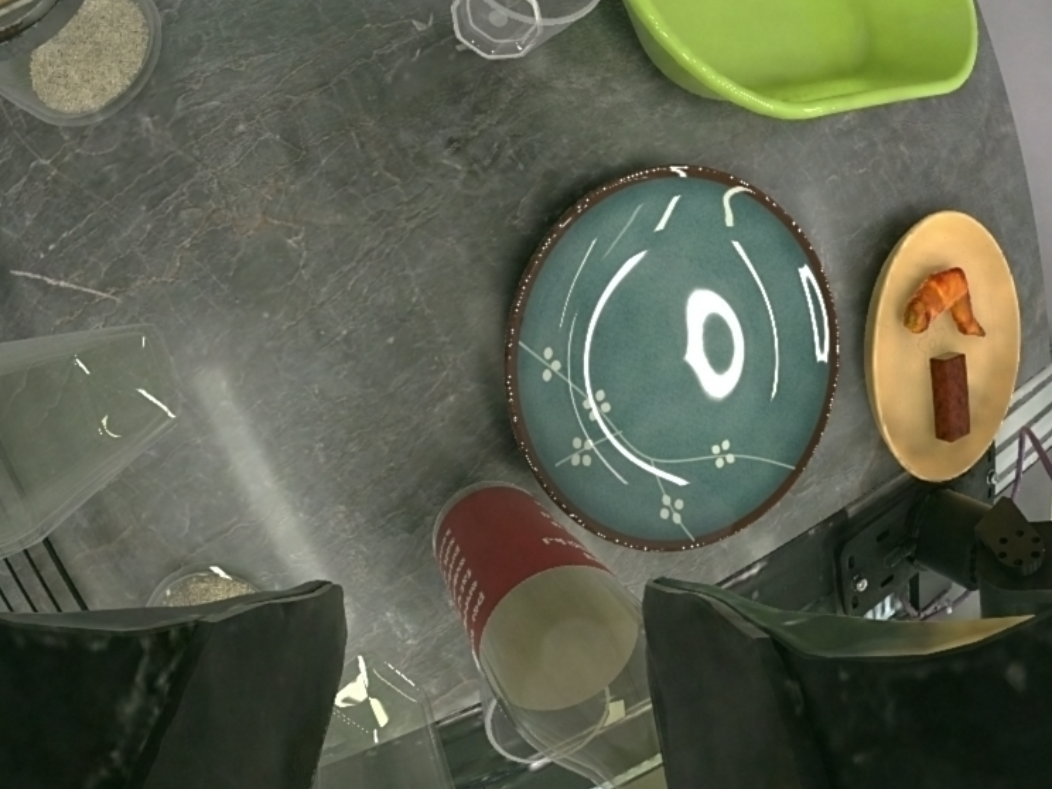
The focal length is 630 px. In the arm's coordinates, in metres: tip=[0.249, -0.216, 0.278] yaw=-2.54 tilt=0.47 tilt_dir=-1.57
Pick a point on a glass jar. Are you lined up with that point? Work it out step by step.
Glass jar: at (79, 60)
Where the gripper would land: (385, 389)
Gap right in the picture ≈ -0.129 m
Gap up in the picture ≈ 0.151 m
Picture right, in the arm's axes = (cos(yaw), sin(yaw)) = (cos(-2.54), sin(-2.54)) = (-0.824, -0.566)
Picture up, in the arm's axes = (-sin(yaw), cos(yaw)) = (0.566, -0.824)
Move = gap right × picture right + gap up × picture up = -0.129 × (-0.824, -0.566) + 0.151 × (0.566, -0.824) = (0.192, -0.051) m
New position = tip + move = (0.249, -0.216) + (0.192, -0.051) = (0.441, -0.267) m
Distance to move = √(0.192² + (-0.051)²) = 0.199 m
Lined up (within 0.02 m)? 0.199 ≥ 0.02, so no
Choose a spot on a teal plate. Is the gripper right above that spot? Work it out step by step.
Teal plate: at (666, 311)
Where the gripper would land: (385, 389)
Gap right in the picture ≈ 0.151 m
Gap up in the picture ≈ 0.037 m
Picture right, in the arm's axes = (cos(yaw), sin(yaw)) = (cos(-2.54), sin(-2.54)) = (-0.824, -0.566)
Picture up, in the arm's axes = (-sin(yaw), cos(yaw)) = (0.566, -0.824)
Move = gap right × picture right + gap up × picture up = 0.151 × (-0.824, -0.566) + 0.037 × (0.566, -0.824) = (-0.103, -0.116) m
New position = tip + move = (0.249, -0.216) + (-0.103, -0.116) = (0.146, -0.332) m
Distance to move = √((-0.103)² + (-0.116)²) = 0.155 m
Lined up (within 0.02 m)? 0.155 ≥ 0.02, so no
